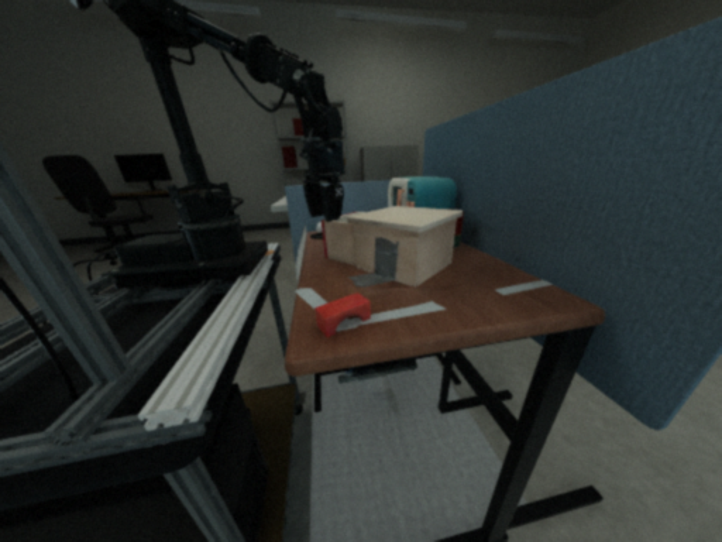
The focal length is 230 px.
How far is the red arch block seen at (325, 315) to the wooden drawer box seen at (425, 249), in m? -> 0.191
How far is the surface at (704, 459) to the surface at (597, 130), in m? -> 1.114
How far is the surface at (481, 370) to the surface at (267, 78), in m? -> 1.197
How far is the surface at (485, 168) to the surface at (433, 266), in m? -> 0.256
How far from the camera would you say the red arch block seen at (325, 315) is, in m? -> 0.255
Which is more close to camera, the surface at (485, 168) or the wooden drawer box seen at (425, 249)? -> wooden drawer box seen at (425, 249)
